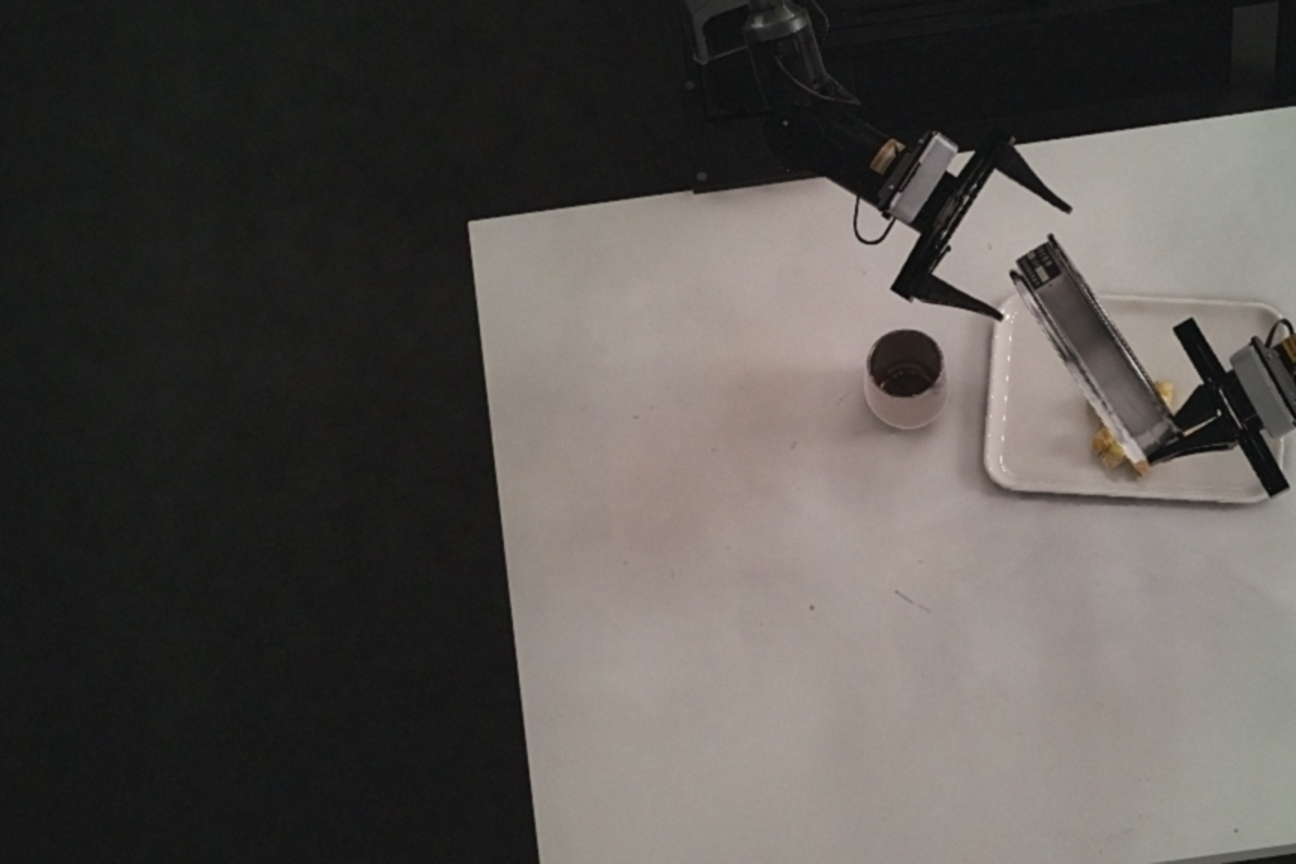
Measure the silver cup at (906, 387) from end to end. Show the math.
Physical size ≈ 8.8 cm
Edge pixels: (906, 328), (906, 428)
Size in the image = 428 − 328 = 100 px
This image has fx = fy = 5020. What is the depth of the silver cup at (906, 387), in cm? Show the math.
Distance from the camera = focal length × physical size ÷ size in the image = 5020 × 8.8 ÷ 100 = 441.8 cm
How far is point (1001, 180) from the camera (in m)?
4.518
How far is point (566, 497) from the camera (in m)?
4.416
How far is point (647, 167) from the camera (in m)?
5.393
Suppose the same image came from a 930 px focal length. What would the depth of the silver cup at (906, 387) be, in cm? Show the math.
Distance from the camera = focal length × physical size ÷ size in the image = 930 × 8.8 ÷ 100 = 81.8 cm
